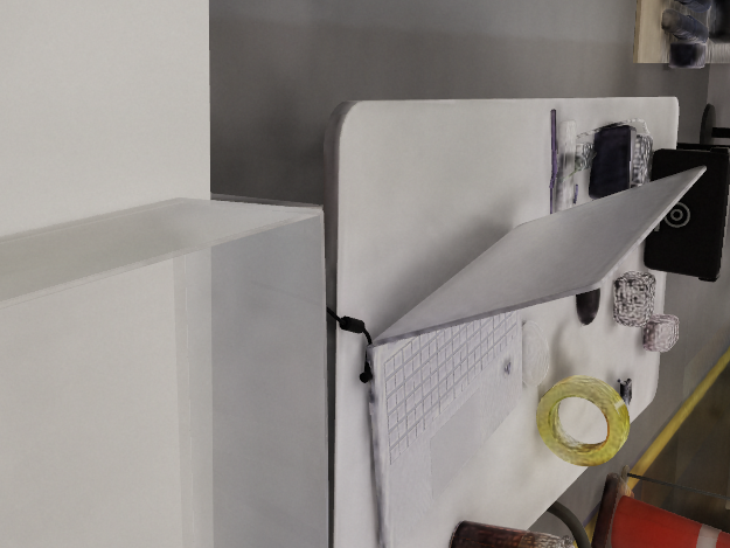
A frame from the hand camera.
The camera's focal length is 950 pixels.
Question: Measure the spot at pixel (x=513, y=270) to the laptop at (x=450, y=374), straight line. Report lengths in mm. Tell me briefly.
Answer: Roughly 168 millimetres in a straight line.

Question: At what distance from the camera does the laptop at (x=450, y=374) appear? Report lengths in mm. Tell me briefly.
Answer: Roughly 1033 millimetres.

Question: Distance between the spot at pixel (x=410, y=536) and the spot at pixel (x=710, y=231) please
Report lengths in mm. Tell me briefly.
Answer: 906 millimetres

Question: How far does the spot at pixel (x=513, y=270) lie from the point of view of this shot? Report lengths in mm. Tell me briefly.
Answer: It's 917 millimetres away.

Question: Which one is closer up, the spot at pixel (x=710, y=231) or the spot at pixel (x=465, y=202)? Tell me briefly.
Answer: The spot at pixel (x=465, y=202) is nearer the lens.

